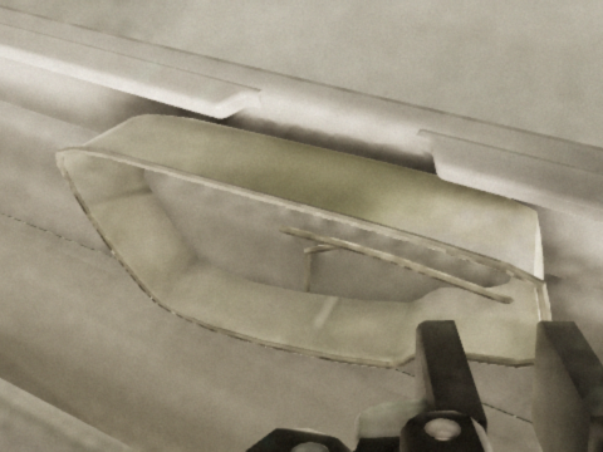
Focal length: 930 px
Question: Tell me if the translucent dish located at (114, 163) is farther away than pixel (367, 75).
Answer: no

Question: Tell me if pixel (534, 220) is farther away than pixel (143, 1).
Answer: no

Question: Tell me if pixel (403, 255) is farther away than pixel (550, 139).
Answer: yes

